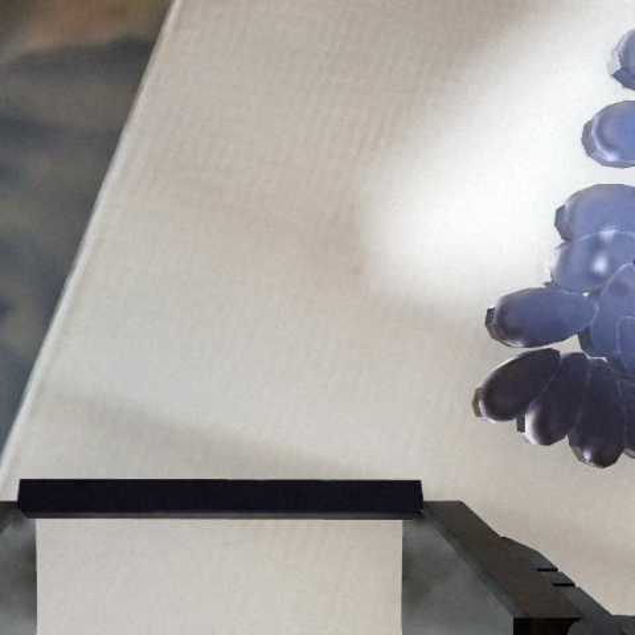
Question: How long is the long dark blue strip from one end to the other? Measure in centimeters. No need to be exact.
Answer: 5 cm

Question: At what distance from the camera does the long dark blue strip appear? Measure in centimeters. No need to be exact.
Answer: 10 cm

